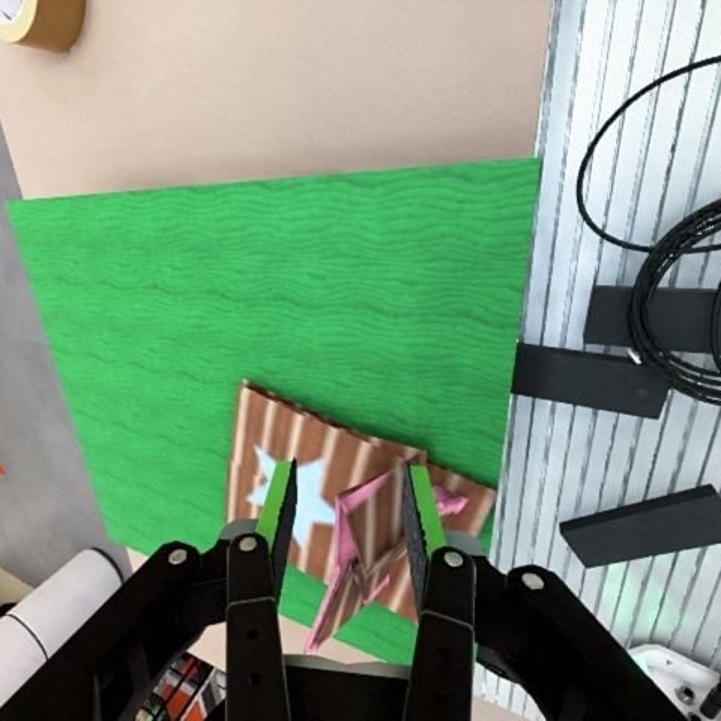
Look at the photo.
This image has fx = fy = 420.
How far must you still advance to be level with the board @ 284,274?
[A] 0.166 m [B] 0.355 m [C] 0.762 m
A
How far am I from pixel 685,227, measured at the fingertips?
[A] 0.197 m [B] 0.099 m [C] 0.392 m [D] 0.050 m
C
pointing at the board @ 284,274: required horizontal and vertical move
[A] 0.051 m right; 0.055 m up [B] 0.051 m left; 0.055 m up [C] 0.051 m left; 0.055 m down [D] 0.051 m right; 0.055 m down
B
